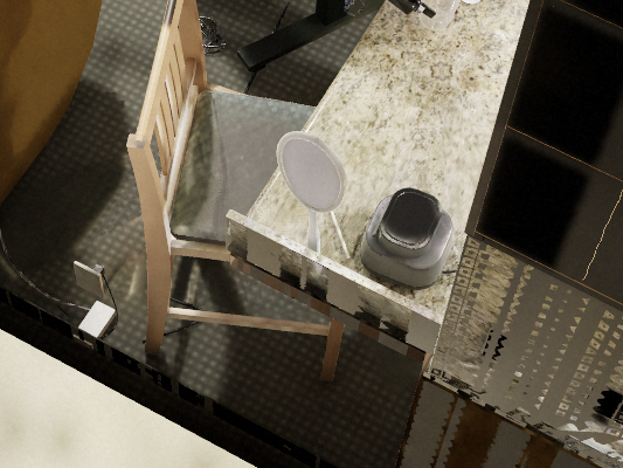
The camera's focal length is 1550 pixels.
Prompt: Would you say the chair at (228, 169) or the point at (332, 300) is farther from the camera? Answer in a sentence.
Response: Between the chair at (228, 169) and the point at (332, 300), the object deeper in the scene is the chair at (228, 169).

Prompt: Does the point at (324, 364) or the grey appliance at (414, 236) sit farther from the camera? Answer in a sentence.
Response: Depth comparison of the point at (324, 364) and the grey appliance at (414, 236): the farther is the point at (324, 364).

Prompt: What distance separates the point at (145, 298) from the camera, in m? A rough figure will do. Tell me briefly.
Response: The scene depth at the point at (145, 298) is 4.1 m.

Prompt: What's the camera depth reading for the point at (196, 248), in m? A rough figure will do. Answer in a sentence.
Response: Looking through the camera, the point at (196, 248) is about 3.5 m away.

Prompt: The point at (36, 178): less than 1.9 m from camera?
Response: no

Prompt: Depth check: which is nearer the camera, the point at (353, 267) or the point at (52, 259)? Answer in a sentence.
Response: Checking the point at (353, 267) against the point at (52, 259), the one with less depth is the point at (353, 267).

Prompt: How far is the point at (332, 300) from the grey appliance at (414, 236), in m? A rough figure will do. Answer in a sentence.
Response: Measured point to point, the point at (332, 300) and the grey appliance at (414, 236) are 0.2 m apart.

